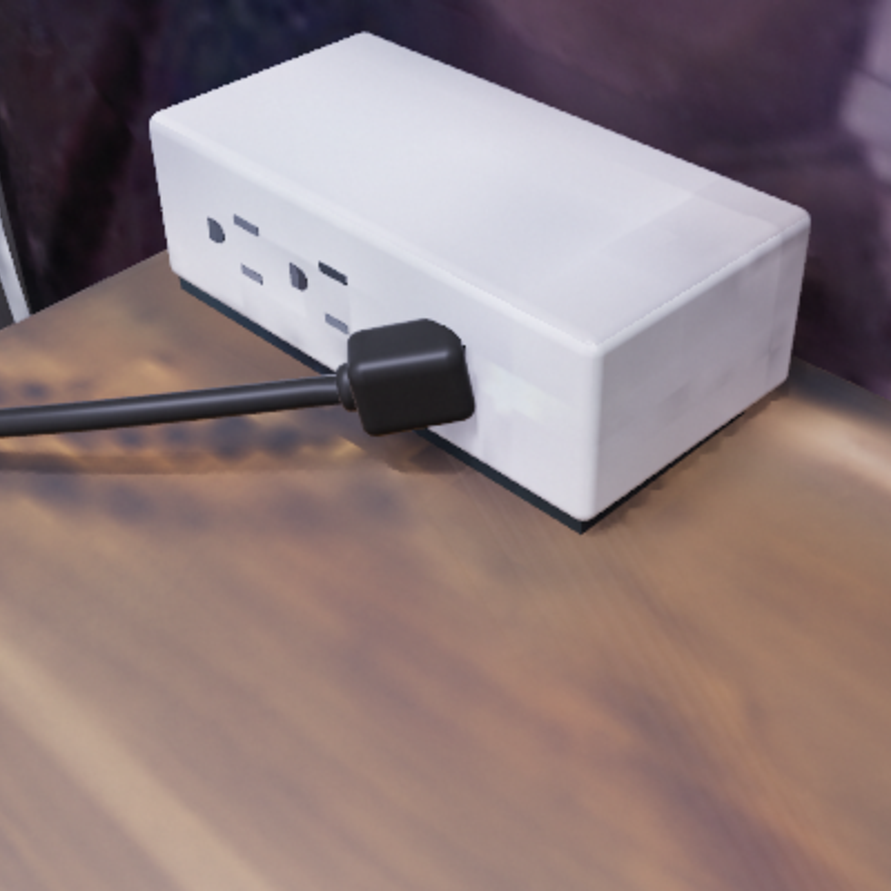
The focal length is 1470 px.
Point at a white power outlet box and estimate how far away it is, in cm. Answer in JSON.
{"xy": [620, 257], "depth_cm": 29.0}
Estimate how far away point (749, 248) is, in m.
0.293
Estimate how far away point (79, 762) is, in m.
0.258
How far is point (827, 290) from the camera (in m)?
0.323
